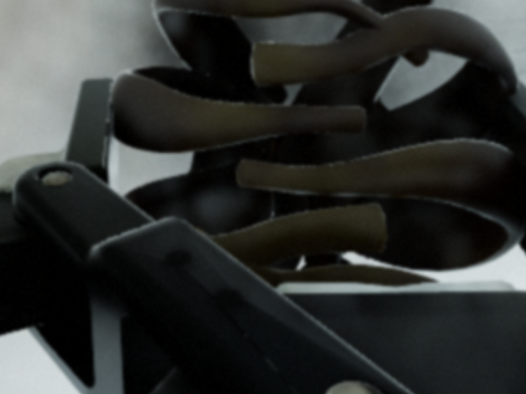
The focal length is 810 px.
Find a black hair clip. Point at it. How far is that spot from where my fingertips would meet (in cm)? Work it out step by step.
Where the fingertips would meet: at (286, 102), depth ≈ 16.9 cm
Black hair clip: at (344, 180), depth ≈ 13.4 cm
Forward = object depth − fingertip depth = 13.4 − 16.9 = -3.5 cm
Right of the fingertips ≈ 0.4 cm
Down from the fingertips ≈ 1.5 cm
Distance = √(forward² + right² + down²) = √((-3.5)² + 0.4² + 1.5²) = 3.8 cm
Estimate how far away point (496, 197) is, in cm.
13.3
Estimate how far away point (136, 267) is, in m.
0.090
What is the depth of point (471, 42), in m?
0.138
